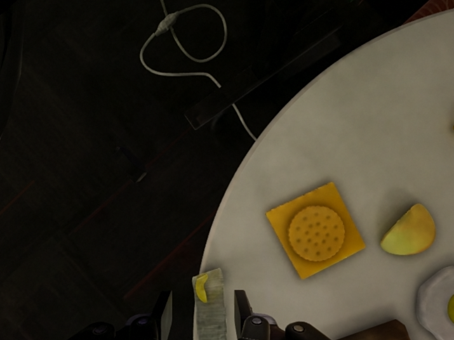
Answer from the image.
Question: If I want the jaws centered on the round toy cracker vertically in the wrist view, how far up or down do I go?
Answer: Up: 3.4 cm

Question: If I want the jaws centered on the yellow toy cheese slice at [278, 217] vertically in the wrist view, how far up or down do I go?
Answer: Up: 5.0 cm

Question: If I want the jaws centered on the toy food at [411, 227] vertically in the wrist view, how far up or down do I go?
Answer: Up: 4.4 cm

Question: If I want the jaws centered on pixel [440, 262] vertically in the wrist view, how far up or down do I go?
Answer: Up: 1.1 cm

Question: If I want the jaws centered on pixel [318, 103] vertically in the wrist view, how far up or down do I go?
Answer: Up: 15.2 cm

